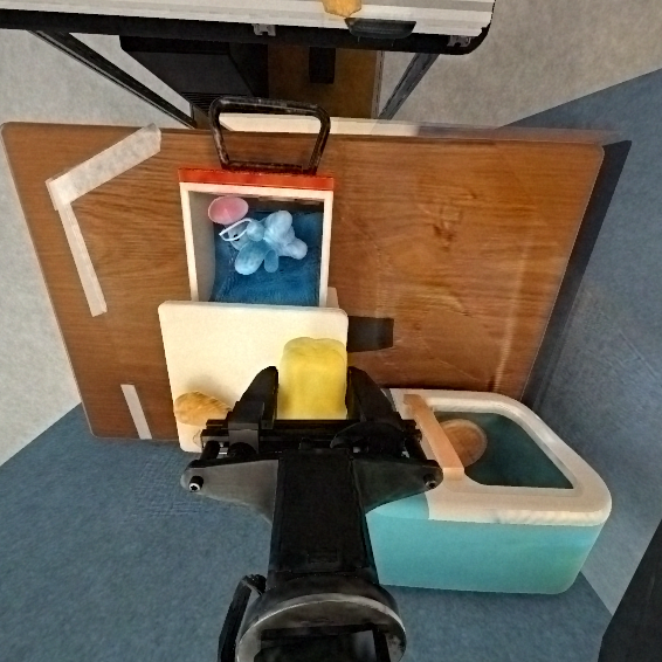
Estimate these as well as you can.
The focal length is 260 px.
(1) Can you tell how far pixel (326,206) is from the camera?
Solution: roughly 7.0 in
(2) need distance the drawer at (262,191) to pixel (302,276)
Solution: roughly 3.5 in
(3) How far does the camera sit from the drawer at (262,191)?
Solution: roughly 6.8 in
